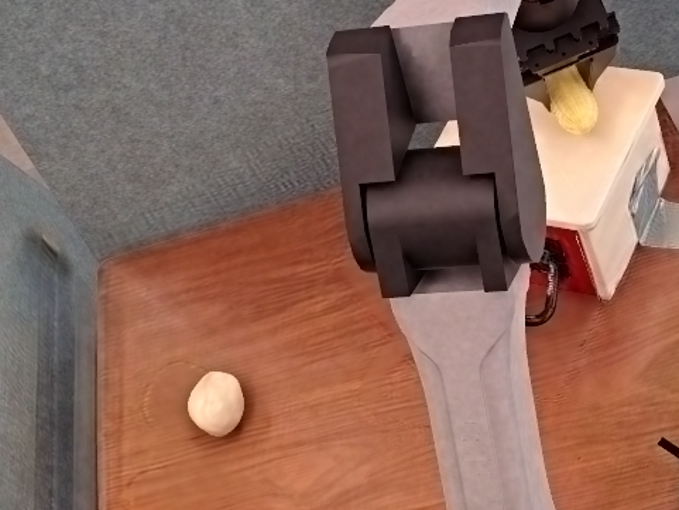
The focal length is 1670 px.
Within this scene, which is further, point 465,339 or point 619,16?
point 619,16

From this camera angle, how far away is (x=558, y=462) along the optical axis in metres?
1.18

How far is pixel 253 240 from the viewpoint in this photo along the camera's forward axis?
1.41m

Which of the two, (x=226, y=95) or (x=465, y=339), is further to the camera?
(x=226, y=95)

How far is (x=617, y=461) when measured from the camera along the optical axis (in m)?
1.16

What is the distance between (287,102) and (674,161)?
0.32 metres

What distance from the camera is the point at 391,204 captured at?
829 millimetres

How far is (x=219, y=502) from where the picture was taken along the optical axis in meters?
1.25

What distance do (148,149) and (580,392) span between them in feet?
1.37

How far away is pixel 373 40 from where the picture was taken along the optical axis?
0.82m

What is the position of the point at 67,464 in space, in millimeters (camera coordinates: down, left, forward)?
(175, 228, 1406)

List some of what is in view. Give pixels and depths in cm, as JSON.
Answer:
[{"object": "pale potato", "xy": [213, 407], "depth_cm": 126.6}]

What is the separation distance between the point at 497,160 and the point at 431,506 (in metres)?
0.44

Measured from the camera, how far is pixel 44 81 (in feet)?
4.32

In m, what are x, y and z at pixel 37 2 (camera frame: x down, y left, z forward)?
(-0.189, 0.226, 1.261)

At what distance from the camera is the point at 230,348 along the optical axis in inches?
52.81

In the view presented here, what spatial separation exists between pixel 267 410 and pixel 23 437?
222 mm
